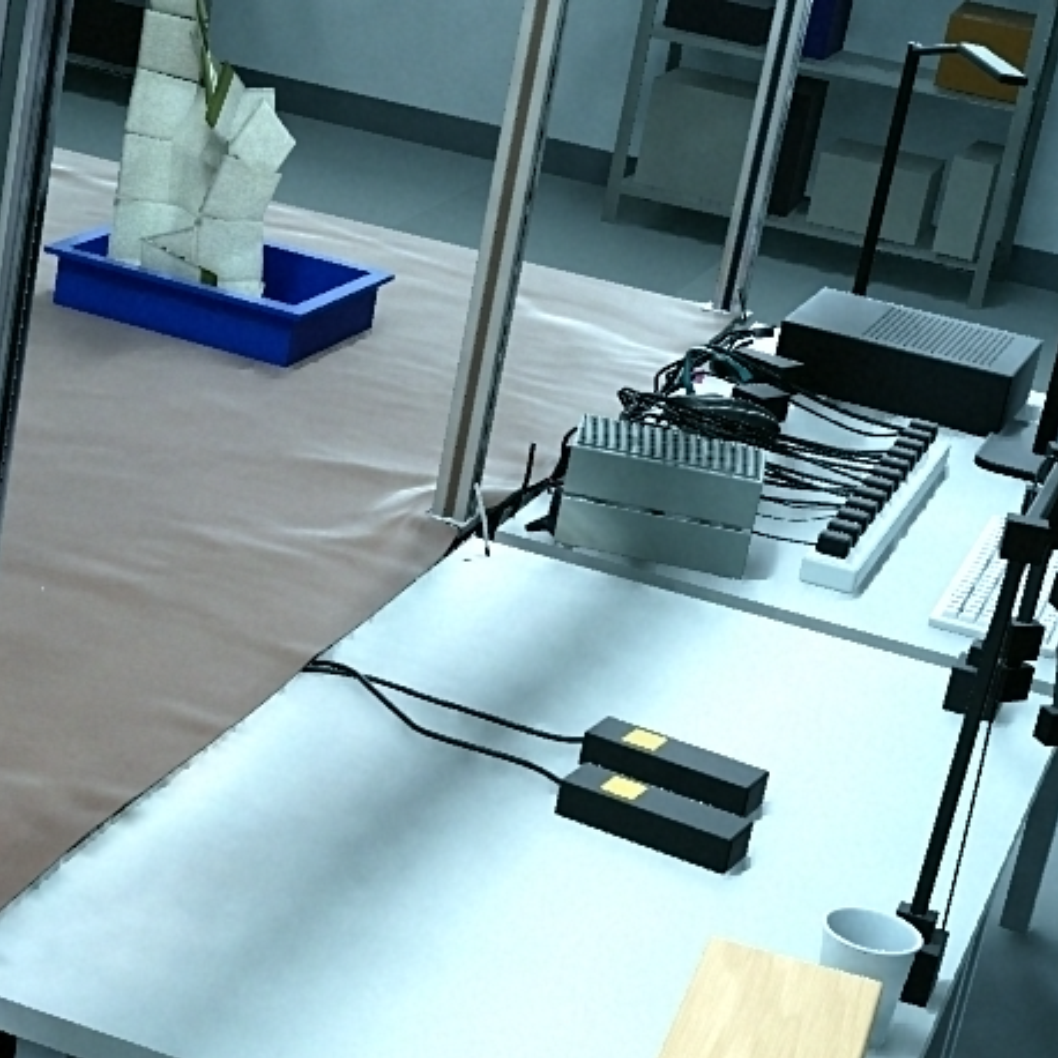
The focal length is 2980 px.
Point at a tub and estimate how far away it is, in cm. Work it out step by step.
Location: (287, 331)
Endpoints: (51, 244), (369, 328)
Size in pixels = sqrt((369 - 51)^2 + (328 - 244)^2) = 329 px
Actual size: about 41.6 cm
Distance = focal length * actual size / size in pixels = 2980 * 41.6 / 329 = 376.8 cm
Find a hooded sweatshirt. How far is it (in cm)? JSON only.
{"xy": [185, 188], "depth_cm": 362.8}
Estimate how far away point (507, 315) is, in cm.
304.6
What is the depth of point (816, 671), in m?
2.889
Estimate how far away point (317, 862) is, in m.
2.318
